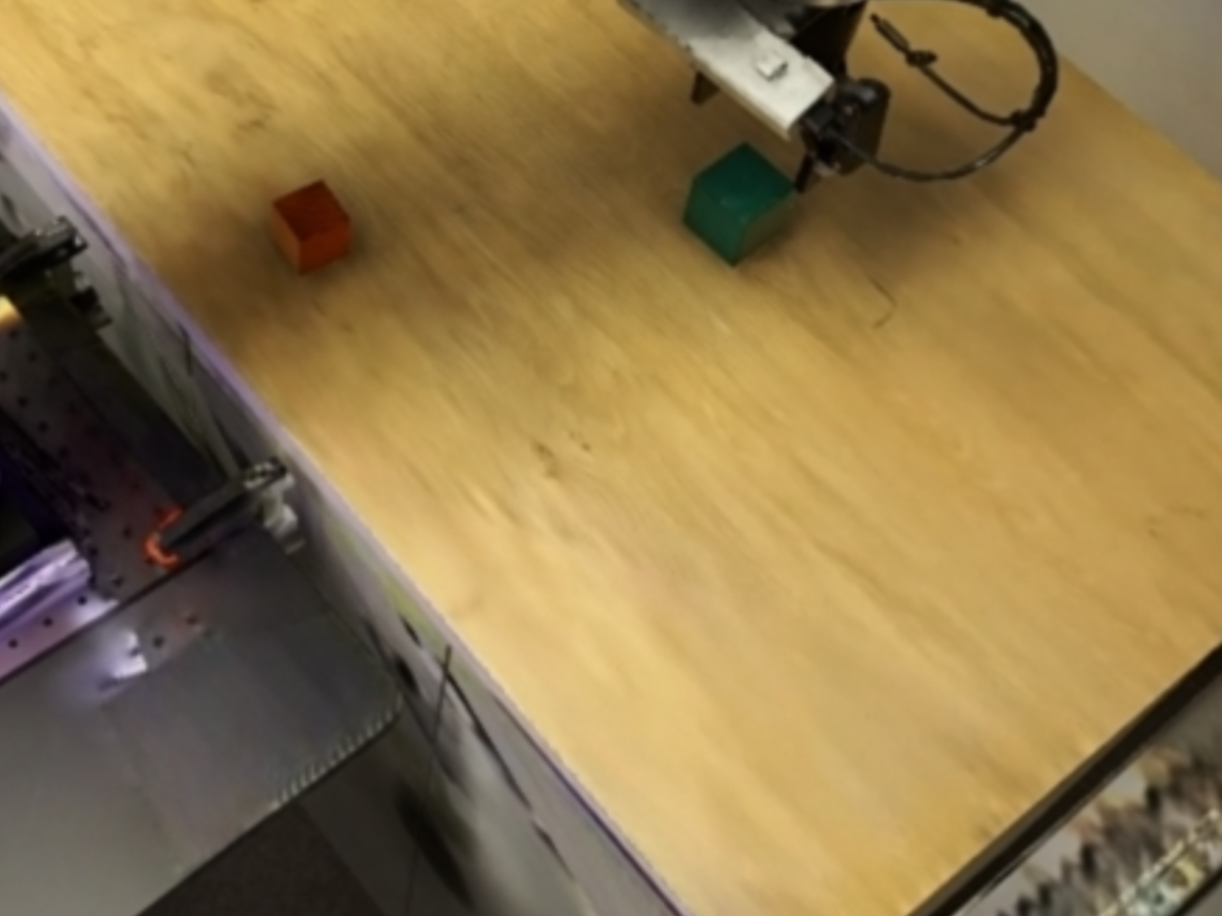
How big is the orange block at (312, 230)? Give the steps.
Real span ~ 5.4 cm
Endpoints: (293, 190), (329, 263)
Apparent span = sqrt((329 - 293)**2 + (263 - 190)**2) = 81 px
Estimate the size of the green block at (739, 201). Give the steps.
Real span ~ 7.0 cm
Endpoints: (701, 240), (775, 165)
Apparent span = sqrt((775 - 701)**2 + (240 - 165)**2) = 105 px
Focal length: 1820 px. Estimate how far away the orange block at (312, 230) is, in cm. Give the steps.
Distance from the camera = focal length * real span / apparent span = 1820 * 5.4 / 81 = 121.3 cm
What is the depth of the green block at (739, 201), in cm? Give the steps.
Distance from the camera = focal length * real span / apparent span = 1820 * 7.0 / 105 = 121.3 cm
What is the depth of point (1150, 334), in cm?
121.1
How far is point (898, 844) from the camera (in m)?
1.022
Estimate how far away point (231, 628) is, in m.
1.178
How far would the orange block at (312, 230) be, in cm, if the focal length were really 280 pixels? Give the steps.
Distance from the camera = focal length * real span / apparent span = 280 * 5.4 / 81 = 18.7 cm
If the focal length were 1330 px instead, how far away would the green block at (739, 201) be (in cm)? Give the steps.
Distance from the camera = focal length * real span / apparent span = 1330 * 7.0 / 105 = 88.7 cm
